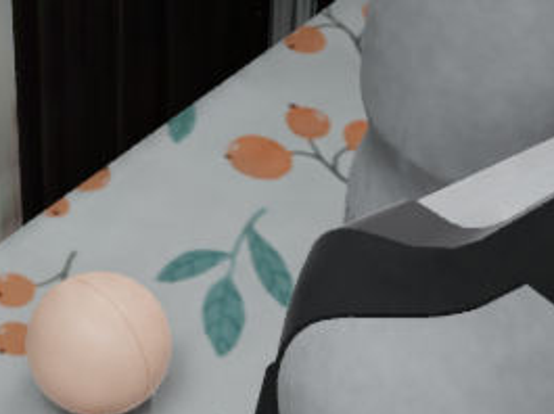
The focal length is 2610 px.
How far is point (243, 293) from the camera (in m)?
1.15
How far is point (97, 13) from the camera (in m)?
1.32
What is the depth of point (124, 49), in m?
1.42
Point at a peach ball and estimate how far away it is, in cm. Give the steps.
Pixel: (113, 362)
Opposite edges: (47, 292), (150, 396)
Span in pixels = √((150 − 47)² + (396 − 292)²) = 146 px
True span ≈ 6.0 cm
Depth = focal length × true span ÷ span in pixels = 2610 × 6.0 ÷ 146 = 107.3 cm
